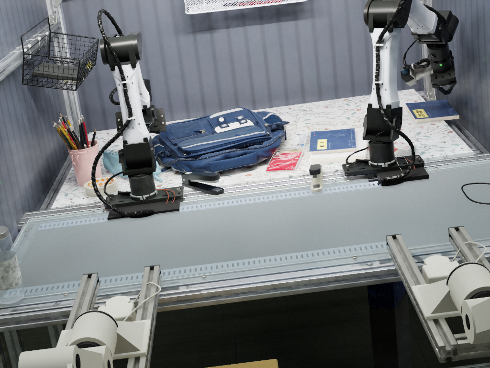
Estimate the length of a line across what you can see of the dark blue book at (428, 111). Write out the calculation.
Physical size ≈ 13.0 cm
Edge pixels: (409, 113), (454, 109)
Size in pixels = √((454 - 409)² + (113 - 109)²) = 45 px
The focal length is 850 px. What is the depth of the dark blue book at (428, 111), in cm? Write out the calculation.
Depth = focal length · physical size / size in pixels = 850 · 13.0 / 45 = 245.6 cm
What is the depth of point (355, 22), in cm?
280.3
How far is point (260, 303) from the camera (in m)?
3.176
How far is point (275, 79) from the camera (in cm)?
286.4
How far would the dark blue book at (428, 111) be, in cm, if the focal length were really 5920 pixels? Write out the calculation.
Depth = focal length · physical size / size in pixels = 5920 · 13.0 / 45 = 1710.2 cm
